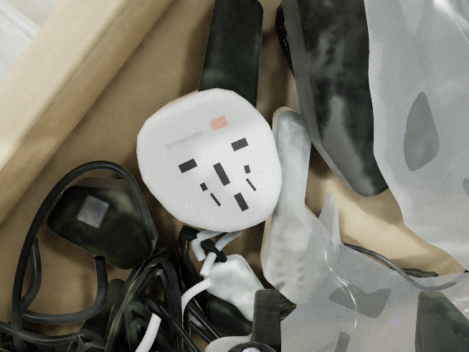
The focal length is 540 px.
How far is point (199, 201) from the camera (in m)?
0.214
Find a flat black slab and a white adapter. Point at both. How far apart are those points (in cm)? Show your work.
Flat black slab: pixel (243, 13), depth ≈ 20.6 cm
White adapter: pixel (224, 160), depth ≈ 21.0 cm
Offset in the image plane ≈ 5.7 cm
Depth offset = 21.0 - 20.6 = 0.4 cm
Total distance = √(offset in the image plane² + depth offset²) = √(5.7² + 0.4²) = 5.7 cm
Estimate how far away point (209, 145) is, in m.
0.206
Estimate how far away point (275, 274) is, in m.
0.234
